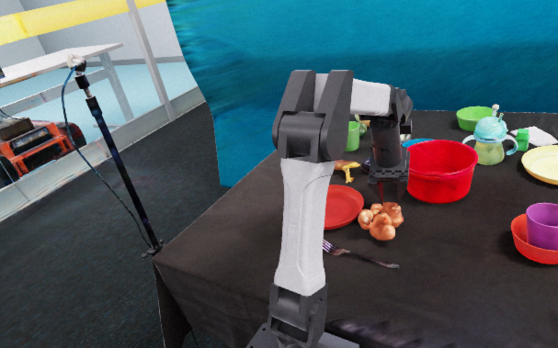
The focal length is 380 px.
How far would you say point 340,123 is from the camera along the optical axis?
0.519 m

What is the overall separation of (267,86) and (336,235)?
39.91 inches

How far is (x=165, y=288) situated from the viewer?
3.314 feet

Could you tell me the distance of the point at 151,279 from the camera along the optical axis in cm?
175.0

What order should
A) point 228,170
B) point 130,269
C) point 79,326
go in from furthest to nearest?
point 228,170 → point 130,269 → point 79,326

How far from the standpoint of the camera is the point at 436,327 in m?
0.643

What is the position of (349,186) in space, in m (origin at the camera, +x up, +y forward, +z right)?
(-0.036, 1.070, 0.199)

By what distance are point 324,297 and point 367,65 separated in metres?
1.064

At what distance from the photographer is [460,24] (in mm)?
1192

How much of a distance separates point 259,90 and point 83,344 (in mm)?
1283

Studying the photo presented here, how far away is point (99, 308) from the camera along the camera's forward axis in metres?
1.650

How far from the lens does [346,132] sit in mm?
537

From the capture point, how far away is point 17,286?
1897 mm

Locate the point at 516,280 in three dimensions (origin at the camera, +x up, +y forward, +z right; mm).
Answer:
(-196, 693, 435)

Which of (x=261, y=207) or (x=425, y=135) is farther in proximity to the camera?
(x=425, y=135)

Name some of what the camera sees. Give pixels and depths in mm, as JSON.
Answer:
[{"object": "small green block", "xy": [524, 141], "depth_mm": 1042}, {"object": "big red pot", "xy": [446, 169], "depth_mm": 1023}, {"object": "yellow plate", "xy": [552, 171], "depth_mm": 947}, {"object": "teddy bear", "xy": [392, 219], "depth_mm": 861}, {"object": "sippy cup", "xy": [488, 152], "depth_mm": 1007}]

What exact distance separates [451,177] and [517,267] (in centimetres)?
23.4

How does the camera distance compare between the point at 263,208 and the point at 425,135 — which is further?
the point at 425,135
